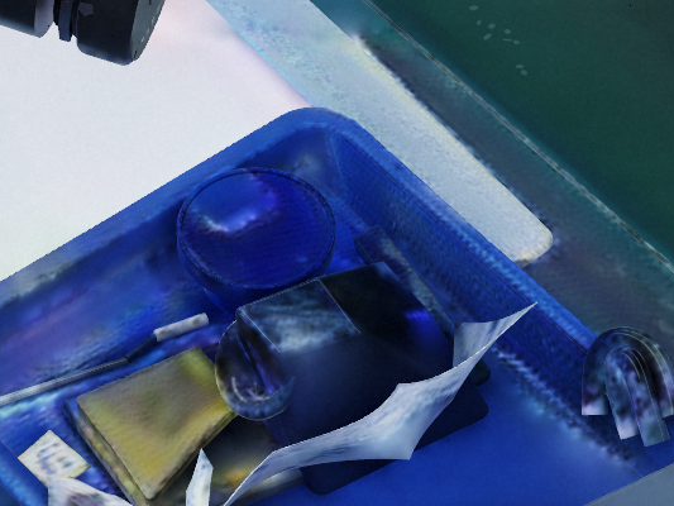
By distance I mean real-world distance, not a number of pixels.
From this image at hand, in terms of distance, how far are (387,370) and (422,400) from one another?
0.026 meters

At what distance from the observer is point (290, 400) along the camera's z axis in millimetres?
1105

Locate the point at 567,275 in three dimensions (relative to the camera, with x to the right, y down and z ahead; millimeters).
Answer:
(101, 10, 1211)

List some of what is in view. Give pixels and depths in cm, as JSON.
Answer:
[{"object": "blue round container", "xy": [234, 235], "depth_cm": 117.3}, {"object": "yellow sponge", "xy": [154, 435], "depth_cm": 113.1}, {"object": "thin grey stick", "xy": [135, 353], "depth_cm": 117.1}]

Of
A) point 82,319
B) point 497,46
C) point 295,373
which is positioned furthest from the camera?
point 497,46

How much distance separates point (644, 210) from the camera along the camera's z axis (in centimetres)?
124.1

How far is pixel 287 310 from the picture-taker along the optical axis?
43.47 inches

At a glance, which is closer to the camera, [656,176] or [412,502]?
[412,502]

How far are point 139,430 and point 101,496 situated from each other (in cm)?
3.6

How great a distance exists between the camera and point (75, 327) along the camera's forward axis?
3.881ft

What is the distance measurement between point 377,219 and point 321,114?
5.3 cm

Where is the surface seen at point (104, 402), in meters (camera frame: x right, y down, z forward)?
(-0.096, 0.062, 1.140)

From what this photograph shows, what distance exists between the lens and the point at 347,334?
1.103 m

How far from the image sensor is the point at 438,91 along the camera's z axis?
4.187ft

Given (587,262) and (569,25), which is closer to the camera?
(587,262)

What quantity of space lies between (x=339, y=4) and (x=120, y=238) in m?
0.192

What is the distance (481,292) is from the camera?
118.5 centimetres

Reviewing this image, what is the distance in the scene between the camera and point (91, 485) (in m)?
1.133
